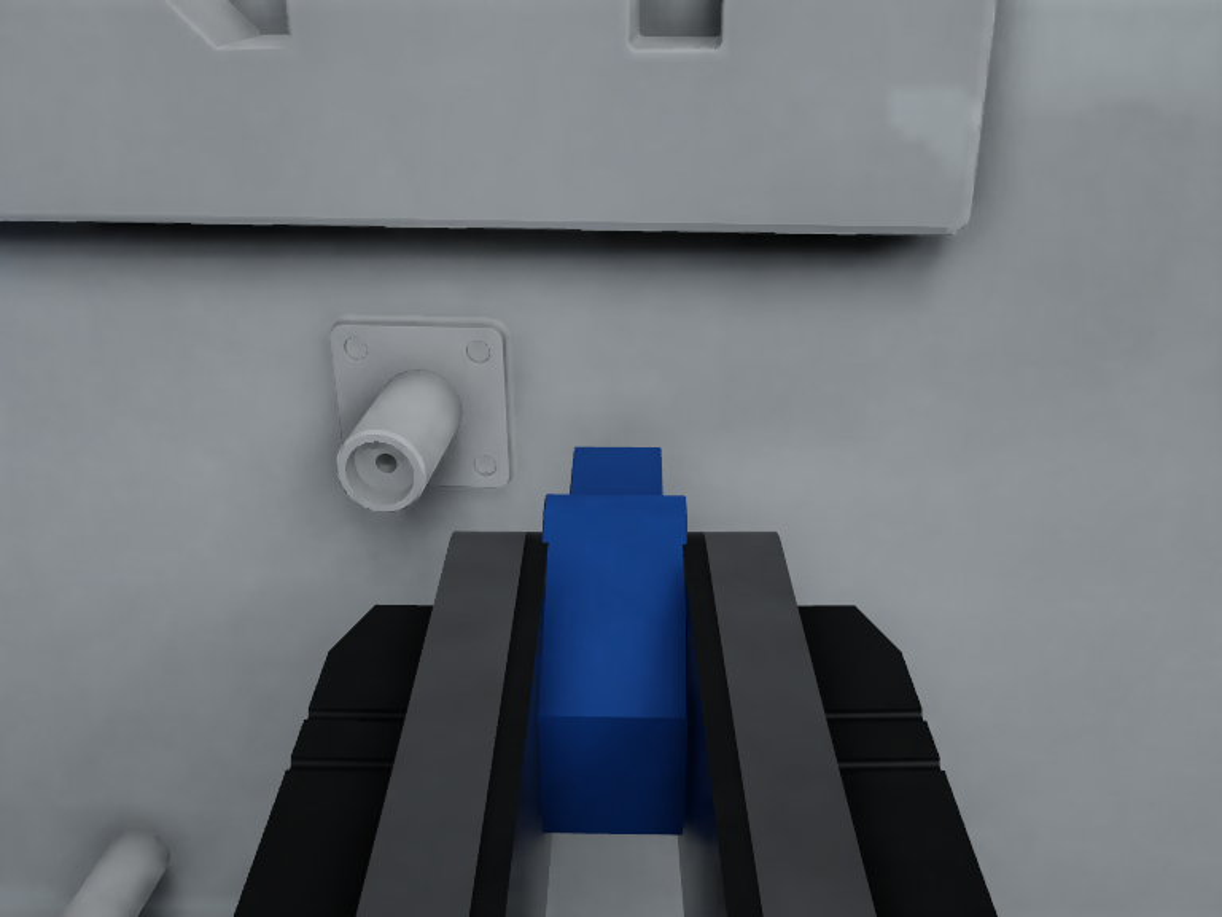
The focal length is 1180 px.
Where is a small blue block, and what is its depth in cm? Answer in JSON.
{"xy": [591, 672], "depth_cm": 7.2}
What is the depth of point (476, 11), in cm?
9.7
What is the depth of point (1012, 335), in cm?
11.2
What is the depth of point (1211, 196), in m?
0.105
